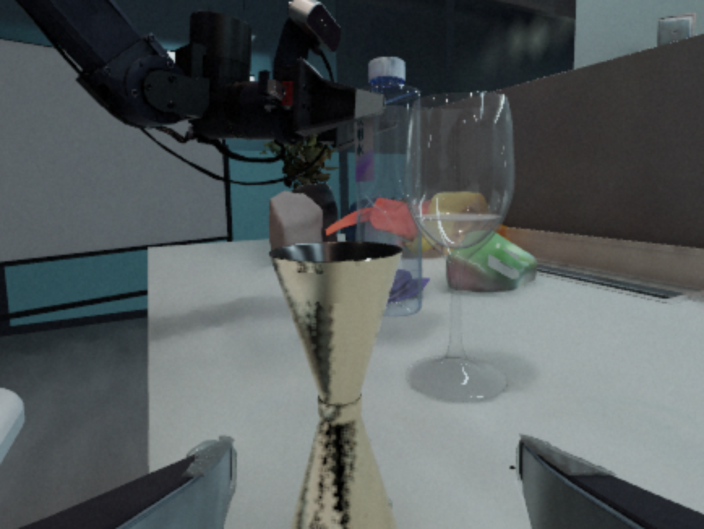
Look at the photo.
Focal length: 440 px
- depth reading for the long brown box at pixel (x=581, y=255): 72.6 cm.
- lens-to-clear stemmed glass at pixel (x=450, y=130) distance: 26.3 cm.
- the spot at (x=286, y=451) distance from lens: 25.1 cm.
- the clear stemmed glass at pixel (x=450, y=130) ↔ the long brown box at pixel (x=581, y=255) distance: 57.3 cm.
- nearer to lens (the spot at (x=536, y=484) / the spot at (x=677, y=158)): The spot at (x=536, y=484).
- est. distance the spot at (x=114, y=39) to the spot at (x=536, y=484): 42.4 cm.
- distance camera to the spot at (x=91, y=451): 158.8 cm.
- distance camera to the spot at (x=111, y=52): 35.7 cm.
